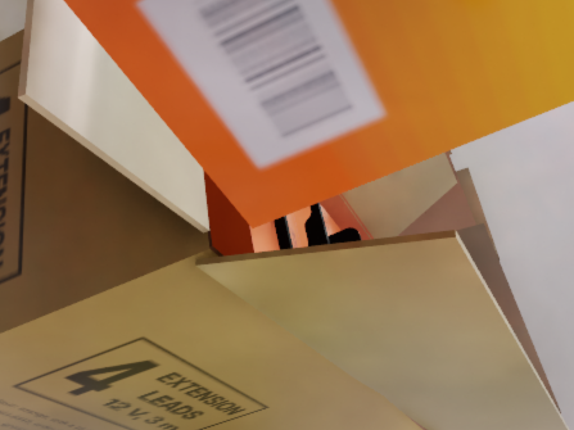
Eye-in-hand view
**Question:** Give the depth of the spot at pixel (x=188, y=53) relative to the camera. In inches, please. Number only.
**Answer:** 3.2

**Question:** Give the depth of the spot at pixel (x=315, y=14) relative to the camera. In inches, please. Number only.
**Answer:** 3.1

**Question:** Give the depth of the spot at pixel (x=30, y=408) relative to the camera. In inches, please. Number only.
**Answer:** 8.6

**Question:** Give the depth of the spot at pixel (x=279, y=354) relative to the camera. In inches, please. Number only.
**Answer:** 8.5

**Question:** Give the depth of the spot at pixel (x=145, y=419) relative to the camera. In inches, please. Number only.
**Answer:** 9.5

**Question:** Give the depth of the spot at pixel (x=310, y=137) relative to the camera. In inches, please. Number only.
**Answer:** 3.7

